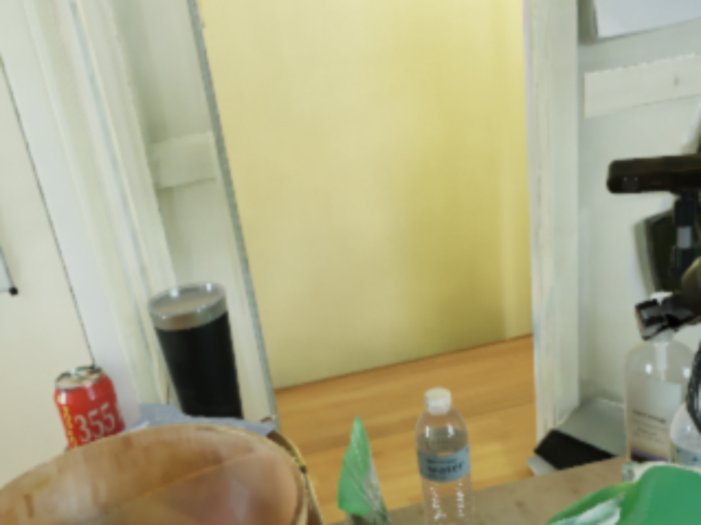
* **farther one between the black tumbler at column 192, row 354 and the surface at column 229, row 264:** the surface at column 229, row 264
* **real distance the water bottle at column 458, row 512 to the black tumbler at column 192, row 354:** 0.4 meters
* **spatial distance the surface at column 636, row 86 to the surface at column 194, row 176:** 1.2 meters
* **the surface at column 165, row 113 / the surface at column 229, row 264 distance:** 0.4 meters
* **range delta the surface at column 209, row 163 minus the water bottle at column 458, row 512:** 1.1 meters
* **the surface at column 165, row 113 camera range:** 1.9 meters
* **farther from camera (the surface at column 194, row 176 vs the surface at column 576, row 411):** the surface at column 576, row 411
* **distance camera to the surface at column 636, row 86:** 2.2 meters
